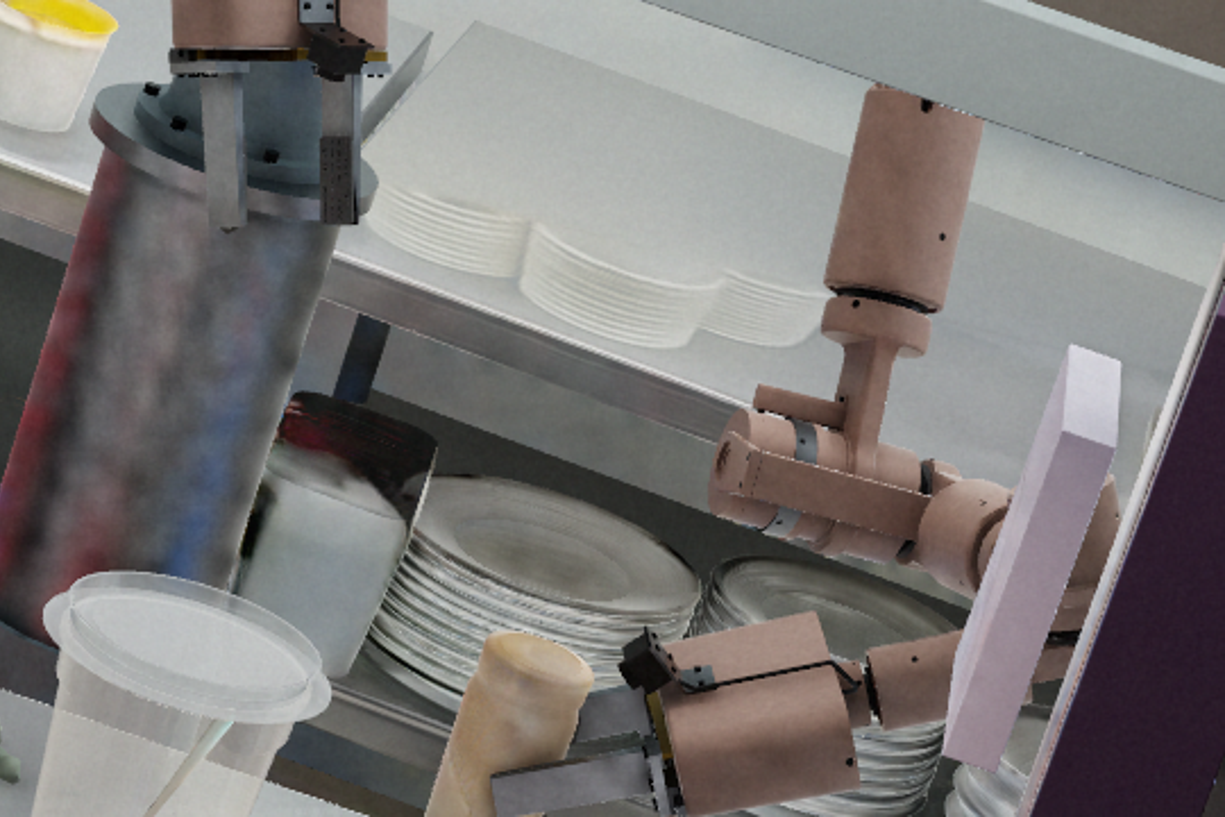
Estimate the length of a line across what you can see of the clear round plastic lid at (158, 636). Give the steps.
True span ~ 15.7 cm
Edge pixels: (47, 603), (330, 688)
Span in the image = sqrt((330 - 47)**2 + (688 - 603)**2) = 295 px
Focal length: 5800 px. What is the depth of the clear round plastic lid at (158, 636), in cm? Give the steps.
Distance from the camera = focal length * true span / span in the image = 5800 * 15.7 / 295 = 308.7 cm
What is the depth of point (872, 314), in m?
3.403
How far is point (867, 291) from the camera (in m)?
3.411
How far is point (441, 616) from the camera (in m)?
4.558
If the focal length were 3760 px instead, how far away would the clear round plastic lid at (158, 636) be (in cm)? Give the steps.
Distance from the camera = focal length * true span / span in the image = 3760 * 15.7 / 295 = 200.1 cm
